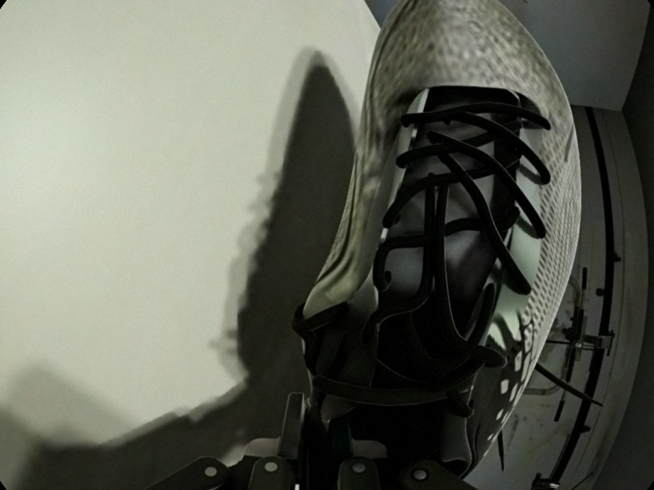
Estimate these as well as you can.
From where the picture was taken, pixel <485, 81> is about 7 centimeters away.
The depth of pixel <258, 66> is 12 centimeters.
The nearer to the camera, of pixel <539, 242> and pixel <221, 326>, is pixel <539, 242>.
